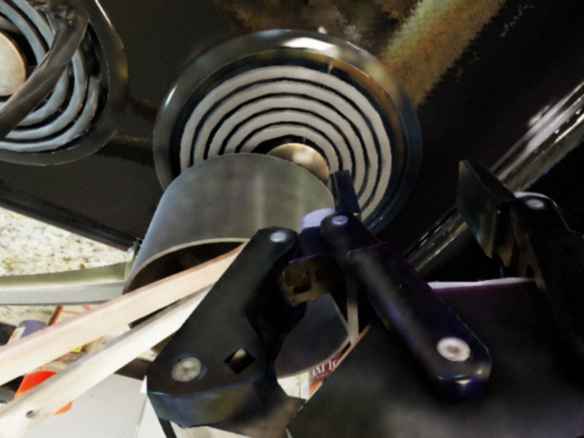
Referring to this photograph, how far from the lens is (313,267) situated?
118mm

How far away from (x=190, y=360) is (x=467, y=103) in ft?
1.065

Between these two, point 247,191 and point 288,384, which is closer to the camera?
point 247,191

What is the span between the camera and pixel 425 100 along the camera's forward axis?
330 mm

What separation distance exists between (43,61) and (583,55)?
1.184ft

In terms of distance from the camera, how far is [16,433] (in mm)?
283

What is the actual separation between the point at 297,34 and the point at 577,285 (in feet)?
0.873

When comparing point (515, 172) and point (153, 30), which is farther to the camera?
point (515, 172)

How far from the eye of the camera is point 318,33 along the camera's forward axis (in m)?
0.296

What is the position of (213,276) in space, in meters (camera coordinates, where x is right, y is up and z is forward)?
(-0.060, -0.045, 0.321)

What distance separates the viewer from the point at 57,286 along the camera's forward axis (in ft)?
0.997

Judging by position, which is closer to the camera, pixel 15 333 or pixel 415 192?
pixel 415 192

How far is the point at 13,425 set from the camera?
279 millimetres

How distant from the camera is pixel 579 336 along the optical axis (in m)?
0.068

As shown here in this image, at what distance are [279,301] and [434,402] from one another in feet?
0.199

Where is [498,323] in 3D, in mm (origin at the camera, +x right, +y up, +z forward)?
(42, -21, 81)

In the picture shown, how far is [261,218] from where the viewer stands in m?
0.276

